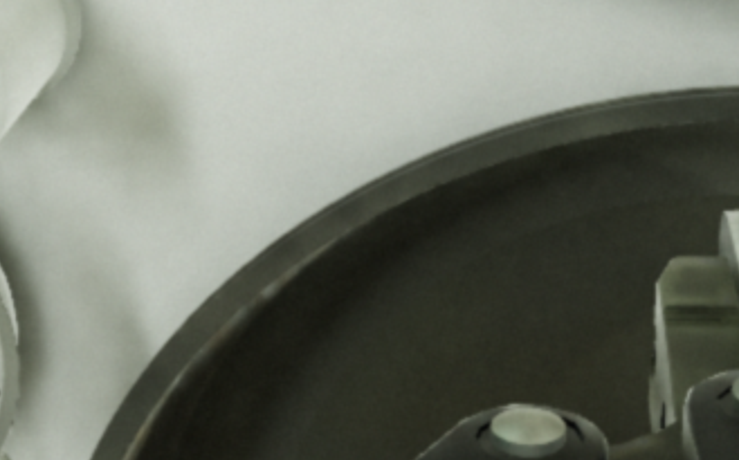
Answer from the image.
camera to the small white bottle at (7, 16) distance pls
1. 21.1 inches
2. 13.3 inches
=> 2
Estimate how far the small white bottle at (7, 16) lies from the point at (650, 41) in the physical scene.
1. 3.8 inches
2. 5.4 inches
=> 2
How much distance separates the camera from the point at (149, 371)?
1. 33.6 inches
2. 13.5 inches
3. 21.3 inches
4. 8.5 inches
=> 2
